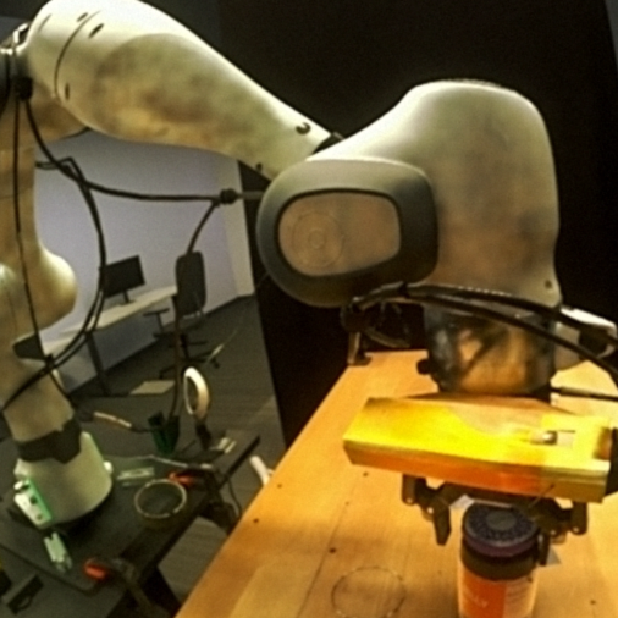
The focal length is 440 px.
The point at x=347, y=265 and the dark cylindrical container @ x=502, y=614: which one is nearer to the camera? the point at x=347, y=265
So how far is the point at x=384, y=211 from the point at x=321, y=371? 100.2 centimetres
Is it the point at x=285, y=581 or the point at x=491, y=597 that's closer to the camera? the point at x=491, y=597
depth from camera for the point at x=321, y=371 119.2 centimetres
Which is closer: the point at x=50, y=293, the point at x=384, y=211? the point at x=384, y=211
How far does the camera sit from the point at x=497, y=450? 17.8 centimetres
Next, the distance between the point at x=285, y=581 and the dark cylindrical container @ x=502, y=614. 25.0 centimetres
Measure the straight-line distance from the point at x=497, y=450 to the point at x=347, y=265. 11.9 centimetres
